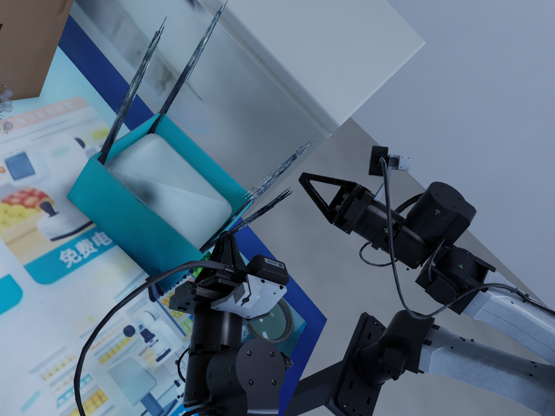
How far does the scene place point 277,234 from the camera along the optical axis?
80.97 inches

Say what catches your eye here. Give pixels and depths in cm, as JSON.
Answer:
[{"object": "open teal box", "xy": [159, 237], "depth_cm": 73.5}]

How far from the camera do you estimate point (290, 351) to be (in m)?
0.870

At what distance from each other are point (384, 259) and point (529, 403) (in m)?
1.604

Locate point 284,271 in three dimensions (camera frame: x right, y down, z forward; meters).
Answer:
(0.007, 0.068, 0.577)

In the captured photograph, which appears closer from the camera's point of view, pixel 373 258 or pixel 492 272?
pixel 492 272

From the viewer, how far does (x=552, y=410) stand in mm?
732

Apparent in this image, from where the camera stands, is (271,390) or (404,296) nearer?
(271,390)

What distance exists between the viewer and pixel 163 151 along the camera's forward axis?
2.667 feet

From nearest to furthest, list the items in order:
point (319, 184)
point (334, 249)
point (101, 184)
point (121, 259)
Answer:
point (101, 184) < point (121, 259) < point (334, 249) < point (319, 184)

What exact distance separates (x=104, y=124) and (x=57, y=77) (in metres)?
0.108

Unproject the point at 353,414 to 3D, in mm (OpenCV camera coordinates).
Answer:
(120, 327, 852)

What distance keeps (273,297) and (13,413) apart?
32.3 cm

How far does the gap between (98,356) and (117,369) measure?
0.030m

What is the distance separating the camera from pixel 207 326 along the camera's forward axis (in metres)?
0.587

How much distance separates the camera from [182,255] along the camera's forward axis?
2.410 ft

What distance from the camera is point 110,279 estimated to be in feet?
2.477

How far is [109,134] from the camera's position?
69.5cm
